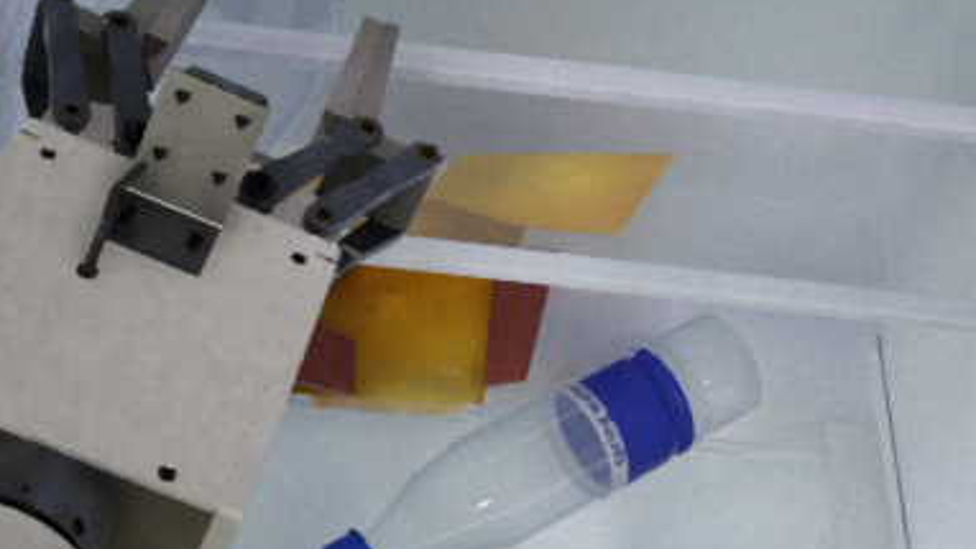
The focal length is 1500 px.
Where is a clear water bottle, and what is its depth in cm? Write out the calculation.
Pixel: (719, 374)
Endpoints: (533, 401), (587, 502)
Apparent size = sqrt((587 - 533)**2 + (502 - 401)**2) = 115 px
Real size ~ 6.5 cm
Depth = focal length * real size / apparent size = 1500 * 6.5 / 115 = 84.8 cm
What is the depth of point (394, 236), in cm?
45.9
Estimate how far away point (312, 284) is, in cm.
38.5
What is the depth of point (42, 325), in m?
0.344
